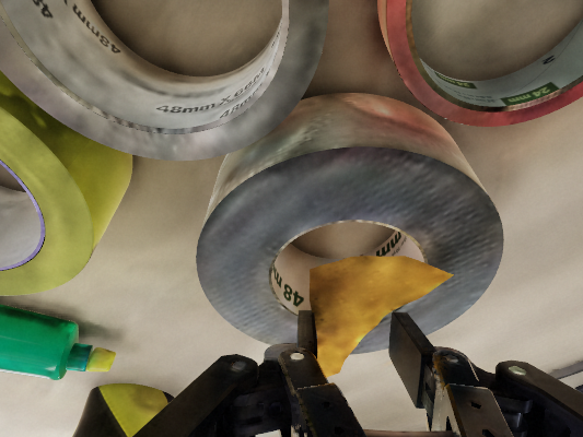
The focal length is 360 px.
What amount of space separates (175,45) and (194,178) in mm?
65

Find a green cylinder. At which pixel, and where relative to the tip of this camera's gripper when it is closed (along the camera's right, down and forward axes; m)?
[0, 342], offset (-0.219, 0.032, 0.083)

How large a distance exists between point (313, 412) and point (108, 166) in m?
0.126

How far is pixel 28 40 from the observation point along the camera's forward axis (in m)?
0.105

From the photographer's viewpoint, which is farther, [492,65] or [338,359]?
[338,359]

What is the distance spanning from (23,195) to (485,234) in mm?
227

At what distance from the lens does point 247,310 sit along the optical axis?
0.184m

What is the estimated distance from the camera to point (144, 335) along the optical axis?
0.955ft

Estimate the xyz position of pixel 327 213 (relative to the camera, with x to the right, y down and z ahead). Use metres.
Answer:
(0.014, -0.002, 0.142)

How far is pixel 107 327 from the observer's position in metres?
0.283

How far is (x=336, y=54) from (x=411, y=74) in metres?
0.035

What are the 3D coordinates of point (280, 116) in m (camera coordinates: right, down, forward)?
(-0.003, -0.033, 0.117)

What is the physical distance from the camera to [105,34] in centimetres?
13.9

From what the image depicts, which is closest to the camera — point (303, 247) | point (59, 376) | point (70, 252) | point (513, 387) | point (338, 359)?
point (513, 387)

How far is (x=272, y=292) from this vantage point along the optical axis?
0.174 meters

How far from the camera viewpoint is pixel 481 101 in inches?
5.47

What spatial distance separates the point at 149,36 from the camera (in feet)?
0.476

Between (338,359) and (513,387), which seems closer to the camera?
(513,387)
